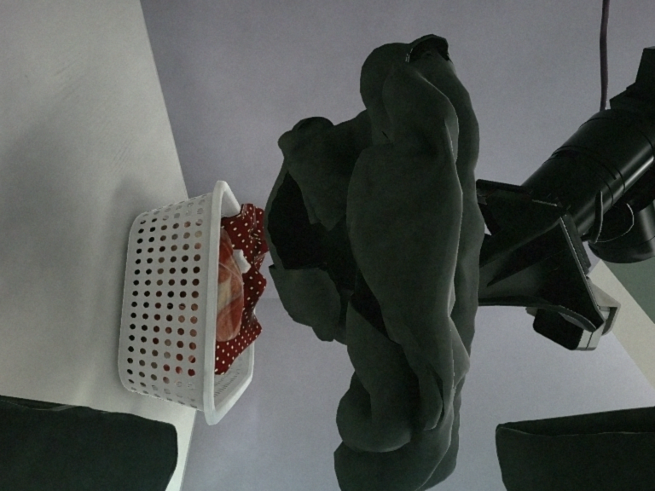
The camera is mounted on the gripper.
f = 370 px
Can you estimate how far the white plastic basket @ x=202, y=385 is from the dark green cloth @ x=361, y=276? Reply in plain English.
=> As the crow flies, the dark green cloth @ x=361, y=276 to the white plastic basket @ x=202, y=385 is 29.4 cm.
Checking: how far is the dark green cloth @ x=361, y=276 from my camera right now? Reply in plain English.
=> The camera sees the dark green cloth @ x=361, y=276 at a depth of 14.3 cm.
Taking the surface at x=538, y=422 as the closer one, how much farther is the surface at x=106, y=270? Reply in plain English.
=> The range offset of the surface at x=106, y=270 beyond the surface at x=538, y=422 is 28.8 cm.
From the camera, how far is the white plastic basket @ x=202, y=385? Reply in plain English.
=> From where the picture was taken, the white plastic basket @ x=202, y=385 is about 37.0 cm away.
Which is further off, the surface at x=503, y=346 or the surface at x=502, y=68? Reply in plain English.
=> Comparing the surface at x=503, y=346 with the surface at x=502, y=68, the object at greater depth is the surface at x=503, y=346.
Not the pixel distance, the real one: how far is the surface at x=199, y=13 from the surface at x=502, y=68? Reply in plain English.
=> The real-world distance between the surface at x=199, y=13 and the surface at x=502, y=68 is approximately 45.3 cm.
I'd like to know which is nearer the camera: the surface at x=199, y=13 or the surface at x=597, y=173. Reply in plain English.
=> Comparing the surface at x=199, y=13 with the surface at x=597, y=173, the nearer to the camera is the surface at x=597, y=173.
